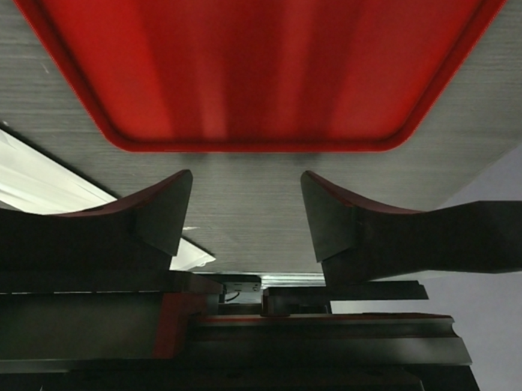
How big is the sideways gap from the hand to pixel [508, 104], and which way? Answer in a sentence. The left-right offset of pixel [508, 104] with respect to the end effector is 16.7cm to the right.
Sideways, where's pixel [201, 158] compared to the fingertips? Answer in a sentence. The side-to-side move that centers the gripper on pixel [201, 158] is 3.7cm to the left.
What's the remaining forward stroke to pixel [201, 158]? Answer in a sentence. For the fingertips to be even with pixel [201, 158], the arm must advance 1.3cm.
